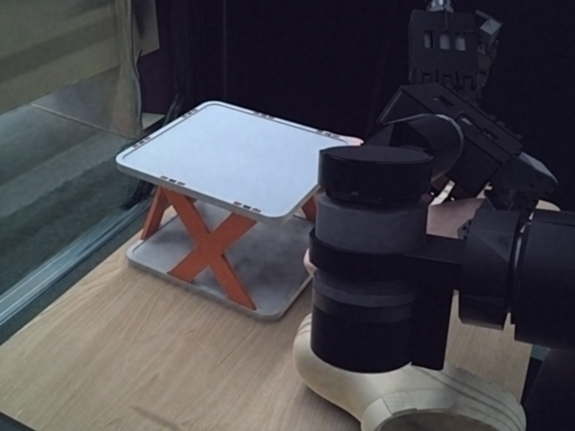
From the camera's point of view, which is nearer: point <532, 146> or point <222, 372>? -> point <222, 372>
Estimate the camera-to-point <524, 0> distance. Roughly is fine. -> ~1.9 metres
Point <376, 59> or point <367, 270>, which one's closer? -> point <367, 270>
